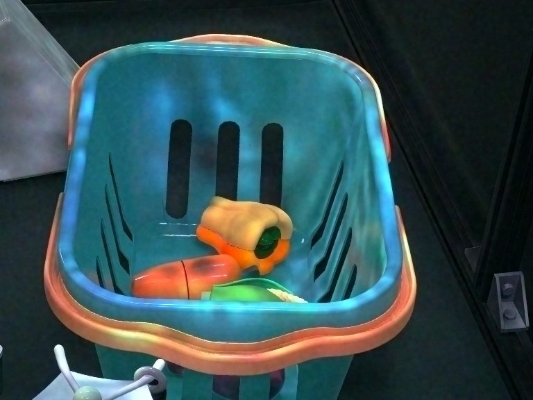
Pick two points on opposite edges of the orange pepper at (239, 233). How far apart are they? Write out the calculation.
True size ≈ 6.1 cm
Opposite edges: (200, 223), (289, 246)
Size in pixels = √((289 - 200)² + (246 - 223)²) = 92 px
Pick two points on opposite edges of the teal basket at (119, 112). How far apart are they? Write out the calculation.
True size ≈ 18.4 cm
Opposite edges: (54, 217), (401, 217)
Size in pixels = 401 - 54 = 347 px
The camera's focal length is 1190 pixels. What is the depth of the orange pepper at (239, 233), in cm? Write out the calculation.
Depth = focal length · true size / size in pixels = 1190 · 6.1 / 92 = 78.9 cm
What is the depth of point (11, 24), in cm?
76.5
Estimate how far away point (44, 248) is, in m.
0.797
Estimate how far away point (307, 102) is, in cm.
77.5
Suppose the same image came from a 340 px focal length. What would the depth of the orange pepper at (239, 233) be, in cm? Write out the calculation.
Depth = focal length · true size / size in pixels = 340 · 6.1 / 92 = 22.5 cm
